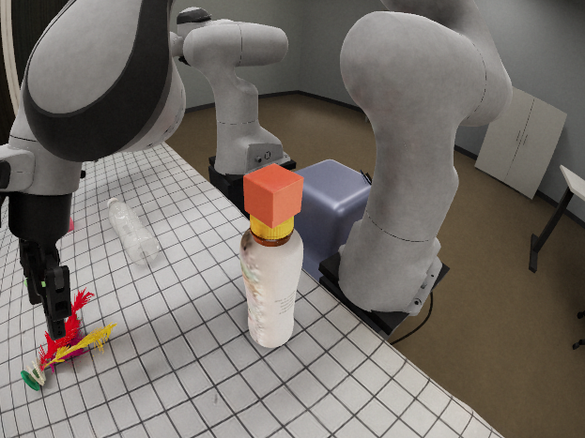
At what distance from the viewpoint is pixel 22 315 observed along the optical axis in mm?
286

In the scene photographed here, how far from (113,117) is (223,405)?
32.6 centimetres

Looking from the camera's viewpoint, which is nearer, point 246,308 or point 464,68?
point 464,68

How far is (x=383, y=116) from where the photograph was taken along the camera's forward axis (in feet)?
0.685

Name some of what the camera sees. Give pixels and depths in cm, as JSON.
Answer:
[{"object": "clear plastic bottle", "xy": [129, 236], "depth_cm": 40.8}, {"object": "orange cube", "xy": [274, 198], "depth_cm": 19.4}, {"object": "white drink bottle", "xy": [273, 293], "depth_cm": 25.2}, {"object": "feathered toy", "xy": [70, 324], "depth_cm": 27.4}]

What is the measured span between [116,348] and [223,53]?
23.54 inches

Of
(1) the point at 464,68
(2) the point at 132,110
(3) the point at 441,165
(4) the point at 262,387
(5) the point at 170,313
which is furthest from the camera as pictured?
(5) the point at 170,313

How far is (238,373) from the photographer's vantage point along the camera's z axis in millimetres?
302

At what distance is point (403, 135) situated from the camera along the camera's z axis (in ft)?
0.723

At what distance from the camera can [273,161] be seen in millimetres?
738

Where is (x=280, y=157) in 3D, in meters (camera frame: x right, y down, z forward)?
(-0.035, -0.180, 0.750)

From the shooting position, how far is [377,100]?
19.2 cm

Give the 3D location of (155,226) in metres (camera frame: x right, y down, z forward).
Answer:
(-0.297, 0.016, 0.520)

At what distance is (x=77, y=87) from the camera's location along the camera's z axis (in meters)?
0.082

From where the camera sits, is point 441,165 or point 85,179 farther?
point 85,179

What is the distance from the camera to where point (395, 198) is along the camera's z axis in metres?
0.284

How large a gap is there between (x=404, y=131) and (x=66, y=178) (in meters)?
0.312

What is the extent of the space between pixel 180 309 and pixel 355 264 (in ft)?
0.913
